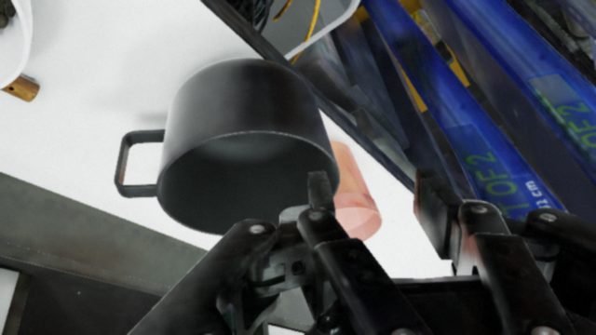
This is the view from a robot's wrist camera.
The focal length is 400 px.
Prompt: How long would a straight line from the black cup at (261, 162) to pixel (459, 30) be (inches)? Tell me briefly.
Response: roughly 28.6 inches

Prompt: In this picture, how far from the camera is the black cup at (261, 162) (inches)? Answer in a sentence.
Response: The black cup at (261, 162) sits about 14.5 inches away.

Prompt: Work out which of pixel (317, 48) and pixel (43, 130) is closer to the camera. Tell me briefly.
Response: Pixel (43, 130), it seems.

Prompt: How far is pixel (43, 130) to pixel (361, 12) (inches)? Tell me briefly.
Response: Close to 44.6 inches.

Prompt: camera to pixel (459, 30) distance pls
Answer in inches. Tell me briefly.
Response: Estimated at 35.2 inches.

